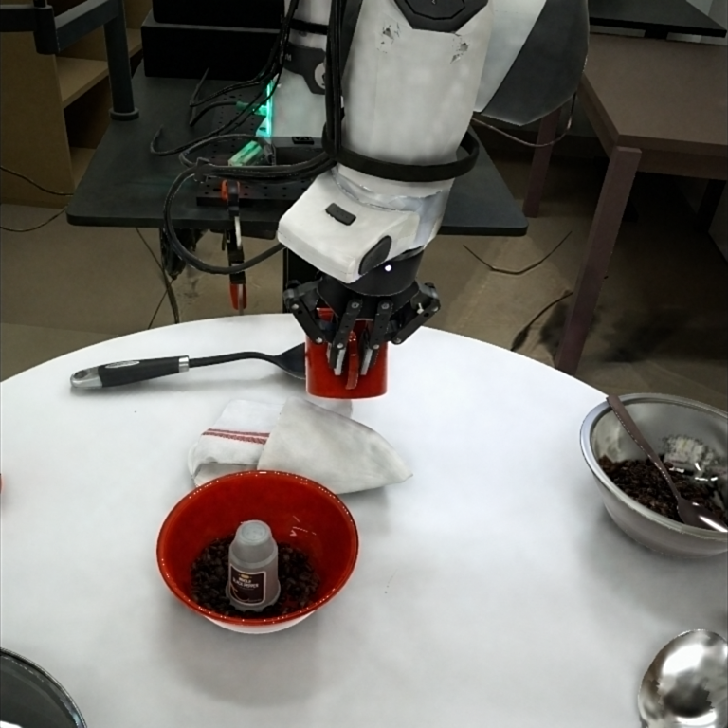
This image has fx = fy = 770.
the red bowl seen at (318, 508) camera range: 69 centimetres
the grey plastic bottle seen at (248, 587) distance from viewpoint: 61 centimetres
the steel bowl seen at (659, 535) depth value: 68 centimetres
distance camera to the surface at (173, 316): 232 centimetres
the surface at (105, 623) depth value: 62 centimetres
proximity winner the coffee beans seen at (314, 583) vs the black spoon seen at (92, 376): The coffee beans
